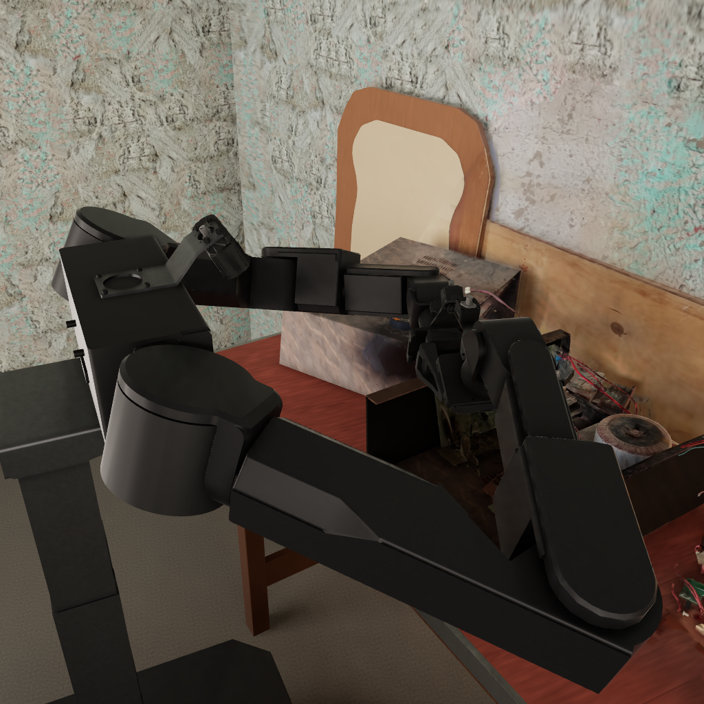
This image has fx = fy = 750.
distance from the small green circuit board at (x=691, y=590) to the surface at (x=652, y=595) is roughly 0.47 meters
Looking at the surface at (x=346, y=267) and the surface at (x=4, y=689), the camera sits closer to the surface at (x=346, y=267).
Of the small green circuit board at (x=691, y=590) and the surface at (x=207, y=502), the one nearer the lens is the surface at (x=207, y=502).
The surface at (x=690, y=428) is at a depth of 1.37 meters.
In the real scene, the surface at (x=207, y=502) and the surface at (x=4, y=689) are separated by 1.42 meters, point to point.
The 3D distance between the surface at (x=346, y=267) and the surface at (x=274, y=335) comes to 0.41 meters.
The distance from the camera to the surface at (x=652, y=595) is 0.55 meters.
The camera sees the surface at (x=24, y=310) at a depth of 2.33 meters.
